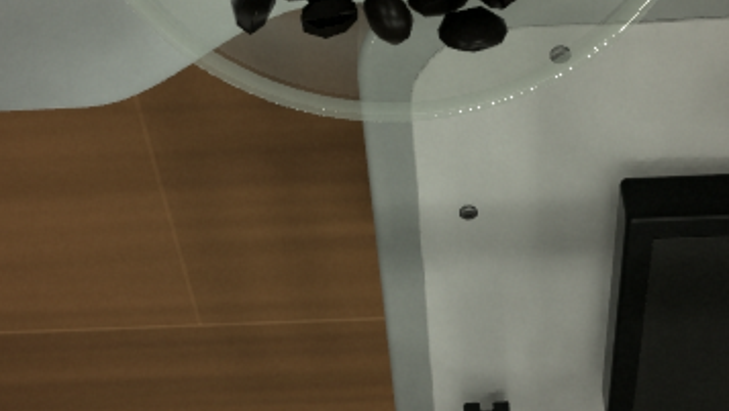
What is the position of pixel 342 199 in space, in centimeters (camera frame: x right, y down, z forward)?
(-2.5, -0.7, 138.4)

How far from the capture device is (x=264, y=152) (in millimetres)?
1335

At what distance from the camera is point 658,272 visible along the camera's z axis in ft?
2.172

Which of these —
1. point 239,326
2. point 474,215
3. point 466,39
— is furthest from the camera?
point 239,326

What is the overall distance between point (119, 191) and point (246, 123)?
183 mm

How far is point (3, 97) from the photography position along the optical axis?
296mm

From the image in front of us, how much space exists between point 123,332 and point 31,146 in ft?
1.068

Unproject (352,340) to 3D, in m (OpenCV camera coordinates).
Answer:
(-0.016, 0.173, 1.567)

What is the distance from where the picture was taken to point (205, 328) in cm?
155.6

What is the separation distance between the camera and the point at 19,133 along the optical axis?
1325 mm

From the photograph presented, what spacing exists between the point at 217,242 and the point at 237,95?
0.231 metres

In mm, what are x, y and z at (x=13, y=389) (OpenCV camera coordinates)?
(-472, 247, 1659)

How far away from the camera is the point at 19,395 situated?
1.669m

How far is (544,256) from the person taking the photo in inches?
27.74

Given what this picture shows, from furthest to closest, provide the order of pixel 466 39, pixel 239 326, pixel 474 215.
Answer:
pixel 239 326 → pixel 474 215 → pixel 466 39

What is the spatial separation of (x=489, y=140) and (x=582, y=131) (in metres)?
0.049

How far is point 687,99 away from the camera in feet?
2.025

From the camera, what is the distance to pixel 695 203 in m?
0.636

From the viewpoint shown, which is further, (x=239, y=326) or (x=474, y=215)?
(x=239, y=326)

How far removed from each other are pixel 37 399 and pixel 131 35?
1.478 meters

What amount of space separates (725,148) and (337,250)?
2.754 ft

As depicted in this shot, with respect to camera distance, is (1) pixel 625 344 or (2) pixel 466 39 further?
(1) pixel 625 344
